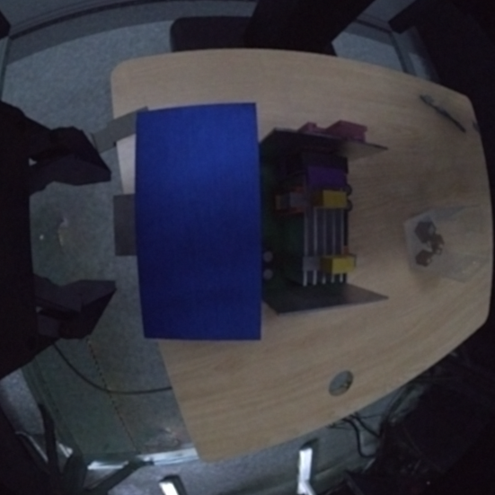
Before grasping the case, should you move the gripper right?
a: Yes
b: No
a
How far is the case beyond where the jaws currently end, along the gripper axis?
7 mm.
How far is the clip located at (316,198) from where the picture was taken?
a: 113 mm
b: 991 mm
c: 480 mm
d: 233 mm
d
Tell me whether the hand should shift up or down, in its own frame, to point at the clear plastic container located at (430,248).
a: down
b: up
a
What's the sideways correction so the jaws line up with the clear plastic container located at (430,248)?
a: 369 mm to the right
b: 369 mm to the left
a
